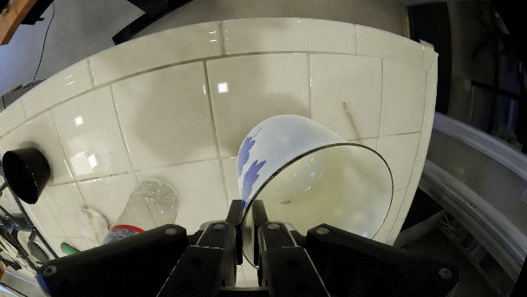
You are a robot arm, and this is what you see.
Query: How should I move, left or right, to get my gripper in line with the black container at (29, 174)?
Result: left
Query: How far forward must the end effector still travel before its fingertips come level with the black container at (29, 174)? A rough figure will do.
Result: 7 centimeters
